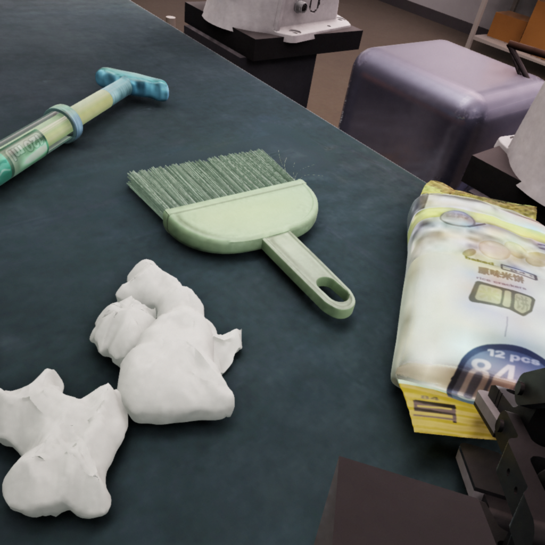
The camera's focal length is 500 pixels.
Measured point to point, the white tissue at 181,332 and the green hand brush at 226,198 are 14 cm apart.
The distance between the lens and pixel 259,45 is 65 cm.
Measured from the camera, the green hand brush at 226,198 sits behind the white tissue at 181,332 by 12 cm.
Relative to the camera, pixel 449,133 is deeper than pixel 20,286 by 31 cm.
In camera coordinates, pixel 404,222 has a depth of 40 cm.
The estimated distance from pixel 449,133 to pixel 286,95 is 26 cm.
